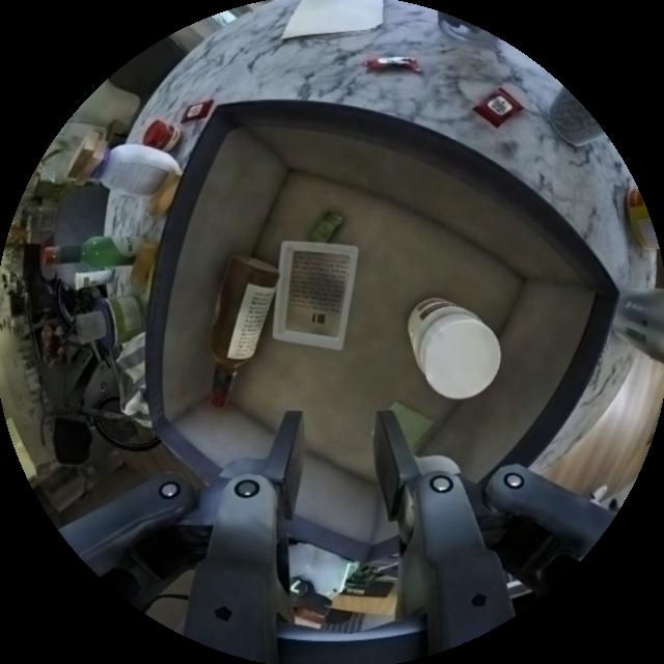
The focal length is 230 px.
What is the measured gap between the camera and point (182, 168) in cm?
23.0

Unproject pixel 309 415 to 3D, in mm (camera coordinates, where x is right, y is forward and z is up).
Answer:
(-26, 259, -97)

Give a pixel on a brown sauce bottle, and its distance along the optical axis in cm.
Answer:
[254,277], 18.5 cm

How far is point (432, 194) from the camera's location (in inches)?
5.25

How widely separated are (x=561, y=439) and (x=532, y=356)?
0.213m

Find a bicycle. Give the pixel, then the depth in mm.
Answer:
(86, 411), 913 mm

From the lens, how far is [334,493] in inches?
8.99

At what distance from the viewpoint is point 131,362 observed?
0.895 feet

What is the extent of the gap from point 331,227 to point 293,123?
10.4cm

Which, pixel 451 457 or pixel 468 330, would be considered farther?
pixel 451 457

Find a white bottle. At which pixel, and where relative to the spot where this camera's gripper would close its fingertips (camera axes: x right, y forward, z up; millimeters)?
(143, 180), offset (-250, 100, 239)

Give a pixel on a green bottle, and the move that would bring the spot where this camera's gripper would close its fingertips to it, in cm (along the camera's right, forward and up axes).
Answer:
(121, 254), offset (-31.9, 14.9, 15.6)

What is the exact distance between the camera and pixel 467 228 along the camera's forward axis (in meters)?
0.155

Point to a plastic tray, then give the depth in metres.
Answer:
(319,271), 0.215 metres

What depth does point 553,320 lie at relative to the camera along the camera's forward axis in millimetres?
117

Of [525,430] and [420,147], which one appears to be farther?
[525,430]

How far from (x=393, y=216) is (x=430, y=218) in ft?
0.109

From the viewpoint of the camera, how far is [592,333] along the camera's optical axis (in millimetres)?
75

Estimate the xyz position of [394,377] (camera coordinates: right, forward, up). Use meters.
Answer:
(0.062, 0.222, -0.045)

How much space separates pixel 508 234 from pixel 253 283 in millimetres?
201

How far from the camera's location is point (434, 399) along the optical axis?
217 mm

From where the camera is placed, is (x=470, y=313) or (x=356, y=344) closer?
(x=470, y=313)

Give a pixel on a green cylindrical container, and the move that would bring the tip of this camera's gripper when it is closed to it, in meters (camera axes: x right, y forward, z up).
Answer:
(131, 319), offset (-0.332, 0.195, 0.061)
